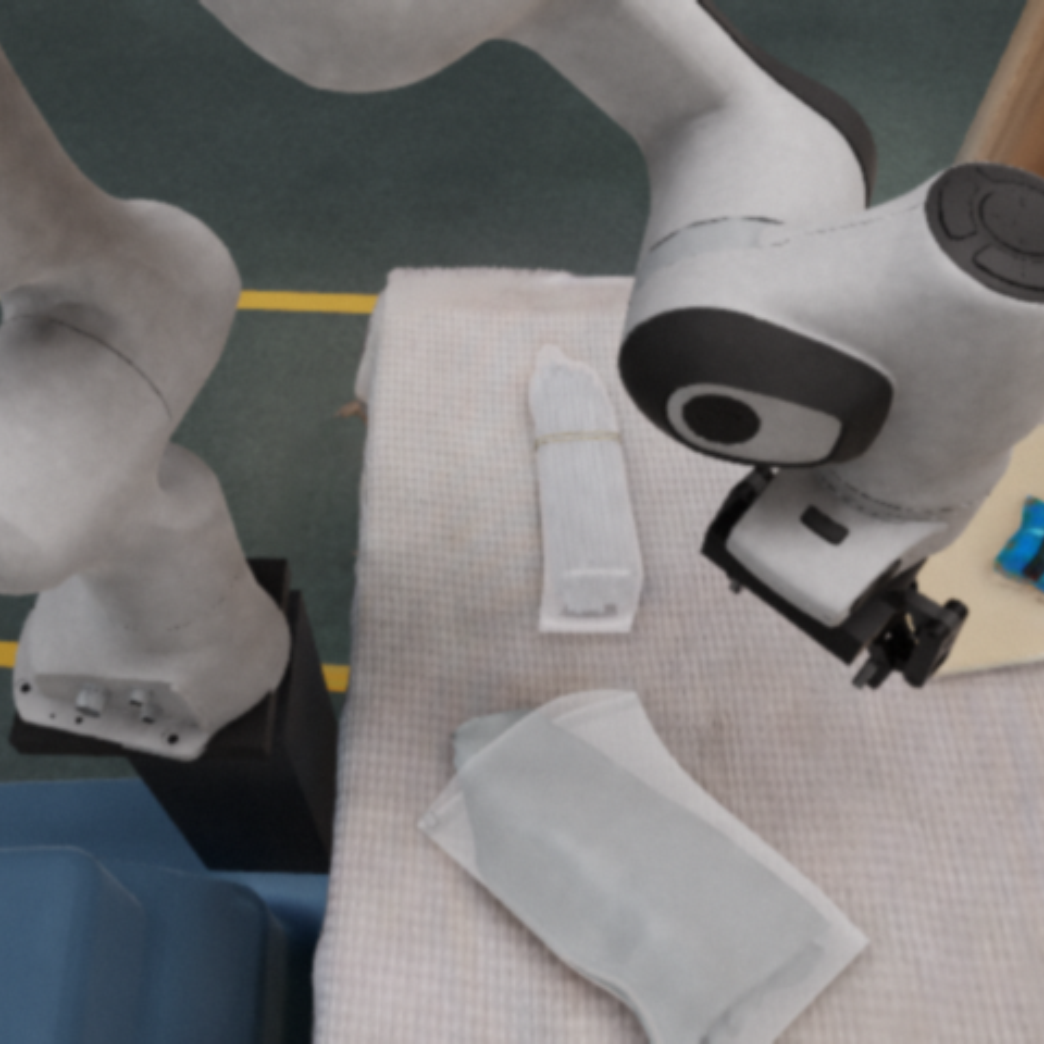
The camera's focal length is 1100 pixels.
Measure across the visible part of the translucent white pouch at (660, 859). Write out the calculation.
Actual size ~ 15.7 cm
Edges: (563, 959), (716, 802)
Apparent size = sqrt((716 - 563)**2 + (959 - 802)**2) = 219 px
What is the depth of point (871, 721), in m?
0.860
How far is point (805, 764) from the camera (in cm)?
84.4
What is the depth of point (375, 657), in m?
0.914
